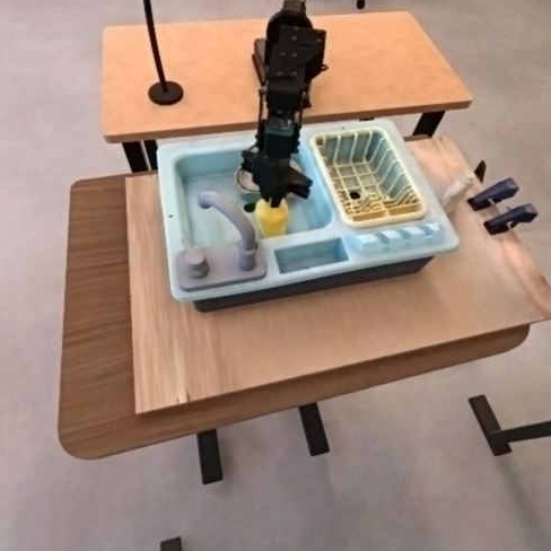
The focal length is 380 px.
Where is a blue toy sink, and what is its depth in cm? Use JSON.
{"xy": [202, 194], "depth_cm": 42.7}
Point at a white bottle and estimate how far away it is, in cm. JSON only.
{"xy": [462, 182], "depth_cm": 57.9}
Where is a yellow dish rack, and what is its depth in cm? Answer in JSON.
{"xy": [383, 219], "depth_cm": 52.4}
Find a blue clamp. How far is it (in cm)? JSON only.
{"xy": [500, 222], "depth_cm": 62.0}
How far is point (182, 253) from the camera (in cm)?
47.3
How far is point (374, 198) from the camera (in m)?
0.562
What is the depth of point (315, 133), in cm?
61.8
